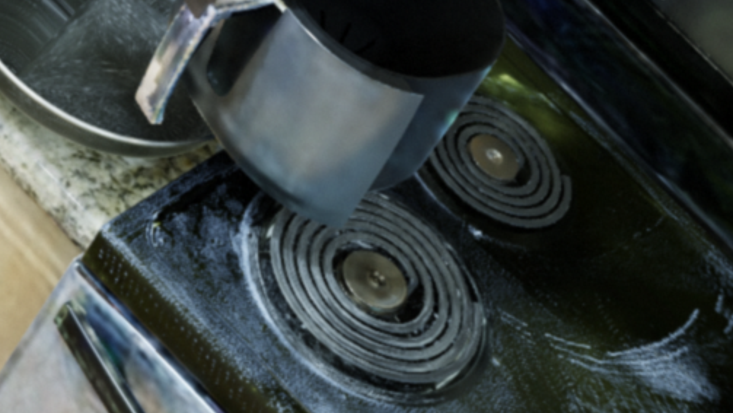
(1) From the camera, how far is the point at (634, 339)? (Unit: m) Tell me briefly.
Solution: Roughly 1.66 m.
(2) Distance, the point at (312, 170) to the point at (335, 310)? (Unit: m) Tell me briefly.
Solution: I'd say 0.14 m.
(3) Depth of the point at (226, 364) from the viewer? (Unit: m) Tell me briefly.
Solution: Estimated at 1.40 m.
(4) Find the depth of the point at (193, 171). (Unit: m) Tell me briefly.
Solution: The point at (193, 171) sits about 1.50 m away.
